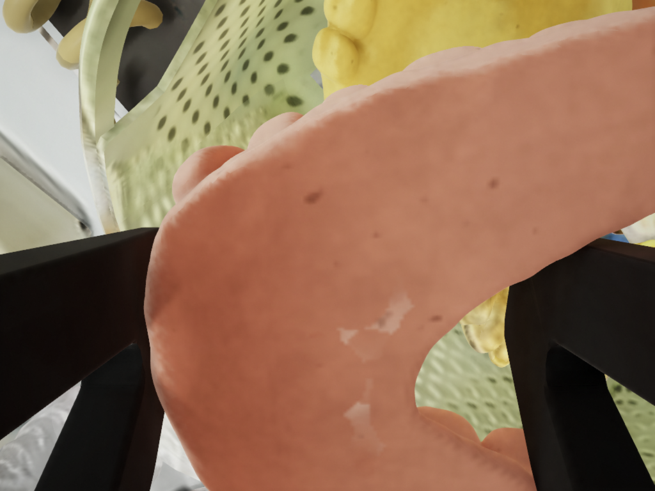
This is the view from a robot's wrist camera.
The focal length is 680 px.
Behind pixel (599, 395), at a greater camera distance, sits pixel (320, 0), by 11.5 cm.
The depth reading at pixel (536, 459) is 6.8 cm.
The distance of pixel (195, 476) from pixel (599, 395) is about 24.5 cm.
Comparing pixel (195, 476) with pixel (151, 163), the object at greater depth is pixel (195, 476).
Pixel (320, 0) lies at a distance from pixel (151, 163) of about 7.0 cm.
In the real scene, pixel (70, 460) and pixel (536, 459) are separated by 4.5 cm, point to point.
